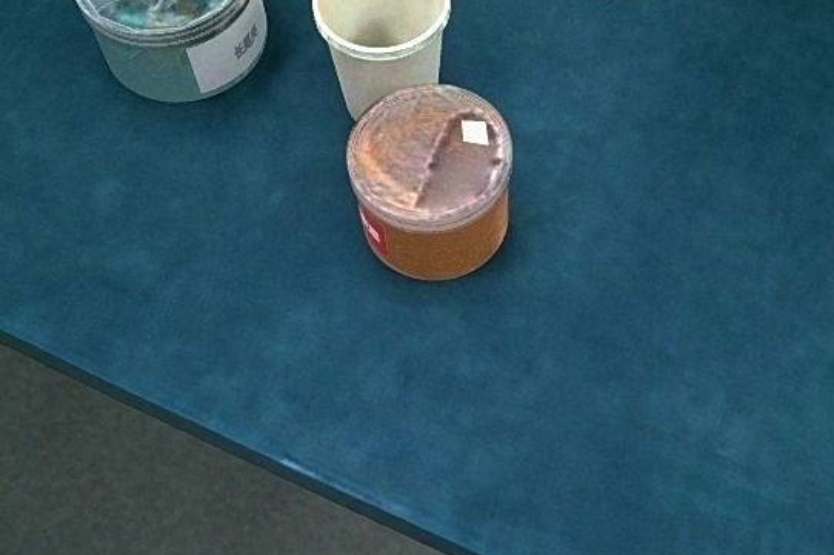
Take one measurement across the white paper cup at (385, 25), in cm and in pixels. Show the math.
Physical size ≈ 6.8 cm
Edge pixels: (329, 46), (450, 1)
Size in the image = √((450 - 329)² + (46 - 1)²) = 129 px
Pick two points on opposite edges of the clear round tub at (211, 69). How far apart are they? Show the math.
Physical size ≈ 9.3 cm
Edge pixels: (113, 74), (267, 30)
Size in the image = √((267 - 113)² + (74 - 30)²) = 160 px
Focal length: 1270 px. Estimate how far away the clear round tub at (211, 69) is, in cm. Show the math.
Depth = focal length × physical size / size in the image = 1270 × 9.3 / 160 = 73.8 cm
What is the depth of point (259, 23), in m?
0.747
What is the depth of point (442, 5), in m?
0.689
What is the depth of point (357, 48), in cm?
65.9
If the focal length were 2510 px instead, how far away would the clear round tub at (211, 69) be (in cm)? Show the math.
Depth = focal length × physical size / size in the image = 2510 × 9.3 / 160 = 145.9 cm
